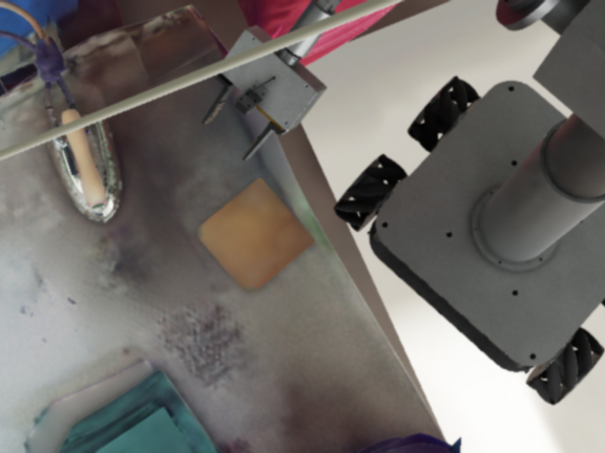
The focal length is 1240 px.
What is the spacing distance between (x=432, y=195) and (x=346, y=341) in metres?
0.624

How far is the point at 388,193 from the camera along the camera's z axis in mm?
2801

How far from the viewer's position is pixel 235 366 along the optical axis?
2156 mm

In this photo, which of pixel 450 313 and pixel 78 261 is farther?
pixel 450 313

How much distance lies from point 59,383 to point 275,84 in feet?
2.189

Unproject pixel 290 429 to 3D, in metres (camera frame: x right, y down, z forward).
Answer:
(-0.021, 0.351, 2.137)

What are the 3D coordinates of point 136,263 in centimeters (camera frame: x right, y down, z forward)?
(-29.5, 6.6, 218.5)

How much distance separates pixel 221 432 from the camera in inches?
83.87

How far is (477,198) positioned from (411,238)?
0.563ft

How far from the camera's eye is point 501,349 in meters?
2.637

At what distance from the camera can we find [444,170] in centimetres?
271.2

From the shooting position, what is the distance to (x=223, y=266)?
219.0cm

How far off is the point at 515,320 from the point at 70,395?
1004 millimetres

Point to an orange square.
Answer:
[235,241]

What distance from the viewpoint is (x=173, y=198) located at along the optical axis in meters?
2.214

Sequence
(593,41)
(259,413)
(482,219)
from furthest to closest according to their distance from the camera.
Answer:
1. (482,219)
2. (259,413)
3. (593,41)

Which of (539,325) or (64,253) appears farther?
(539,325)

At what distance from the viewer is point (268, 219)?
221.2cm
